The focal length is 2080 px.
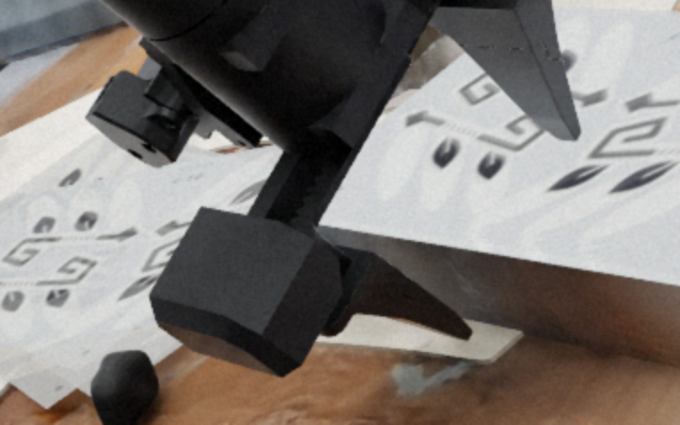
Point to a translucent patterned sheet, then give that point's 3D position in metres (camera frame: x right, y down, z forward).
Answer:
(40, 384), at (-0.119, 0.068, 0.825)

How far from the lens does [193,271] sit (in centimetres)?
64.3

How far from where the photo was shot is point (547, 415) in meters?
0.665

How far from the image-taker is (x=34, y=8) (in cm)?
121.5

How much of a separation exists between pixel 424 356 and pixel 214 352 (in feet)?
0.347

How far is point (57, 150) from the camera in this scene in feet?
3.477

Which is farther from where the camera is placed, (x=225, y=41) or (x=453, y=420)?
(x=453, y=420)

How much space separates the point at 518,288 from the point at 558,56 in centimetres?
7.9

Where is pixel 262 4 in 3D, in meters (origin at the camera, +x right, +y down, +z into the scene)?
(-0.023, -0.061, 0.608)

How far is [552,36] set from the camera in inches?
26.89

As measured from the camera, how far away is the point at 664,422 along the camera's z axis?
634mm

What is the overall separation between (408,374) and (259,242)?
0.119m

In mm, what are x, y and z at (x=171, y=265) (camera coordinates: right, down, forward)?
(-53, 17, 653)

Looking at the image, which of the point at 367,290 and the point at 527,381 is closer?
the point at 367,290

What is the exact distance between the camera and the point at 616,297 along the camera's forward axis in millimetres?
657

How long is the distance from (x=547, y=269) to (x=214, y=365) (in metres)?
0.168

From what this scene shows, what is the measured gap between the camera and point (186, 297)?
2.090 feet
